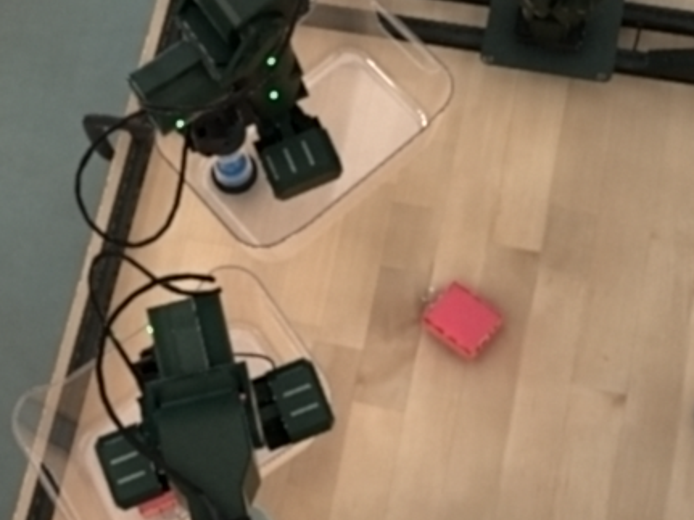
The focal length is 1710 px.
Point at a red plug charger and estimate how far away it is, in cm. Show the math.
Location: (470, 330)
Edge pixels: (436, 301), (487, 340)
Apparent size = sqrt((487 - 436)**2 + (340 - 301)**2) = 64 px
True size ~ 5.8 cm
Depth = focal length * true size / apparent size = 1710 * 5.8 / 64 = 155.0 cm
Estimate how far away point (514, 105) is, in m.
1.665
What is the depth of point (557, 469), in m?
1.515
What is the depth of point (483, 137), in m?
1.655
